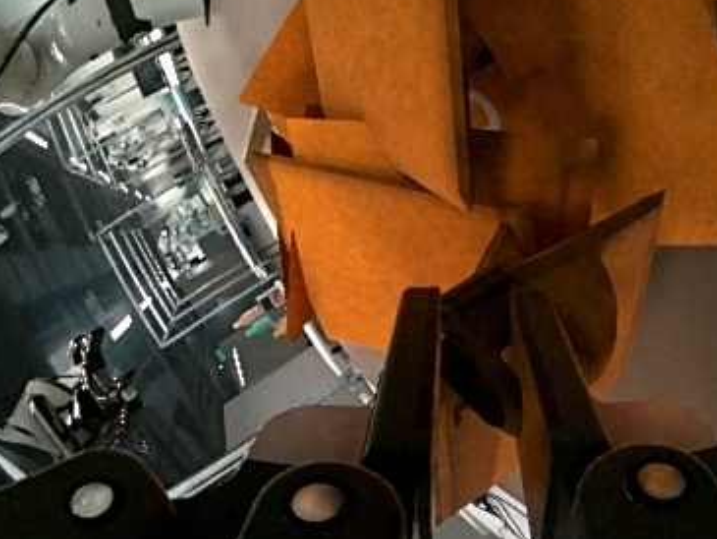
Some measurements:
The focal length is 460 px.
[request] Of pixel 586,530 and pixel 399,185, is the latter farther from the camera?
[reply] Yes.
[request] Can you tell how far pixel 189,486 is from the camera?
[reply] 51.5 in.
[request] Length of the straight line joining pixel 511,65 and pixel 586,530?
[reply] 6.0 in.
[request] Distance of pixel 694,229 from the lens?
[reply] 4.8 in.
[request] Okay, pixel 511,65 versus pixel 676,4: which one's closer to the camera?
[reply] Pixel 676,4.
[request] how far away is pixel 334,246 from the camera in this shot
[reply] 5.7 in.
